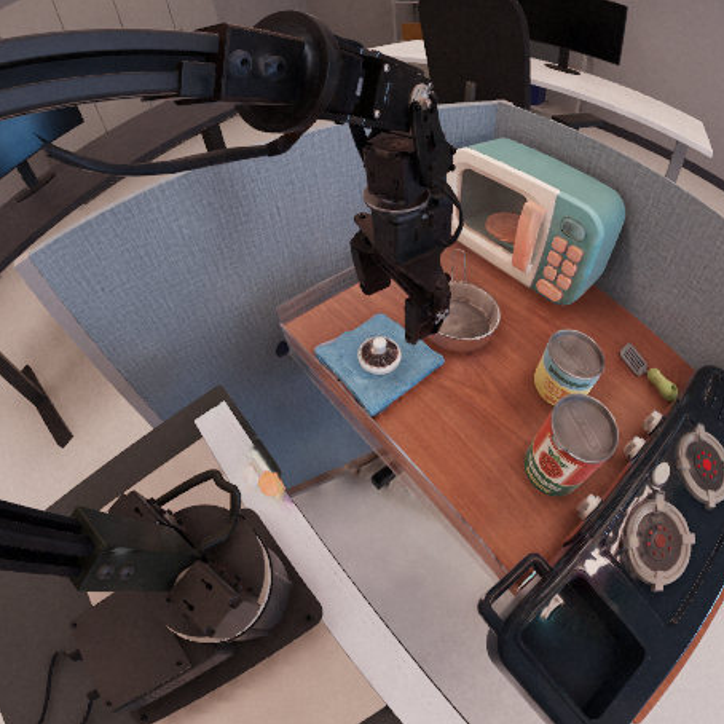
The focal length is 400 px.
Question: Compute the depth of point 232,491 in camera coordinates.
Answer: 240mm

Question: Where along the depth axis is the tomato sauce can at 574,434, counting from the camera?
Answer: 301mm

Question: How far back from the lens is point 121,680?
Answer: 193mm

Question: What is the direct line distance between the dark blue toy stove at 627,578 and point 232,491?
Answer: 325mm

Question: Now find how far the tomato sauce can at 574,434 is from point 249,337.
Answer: 486mm

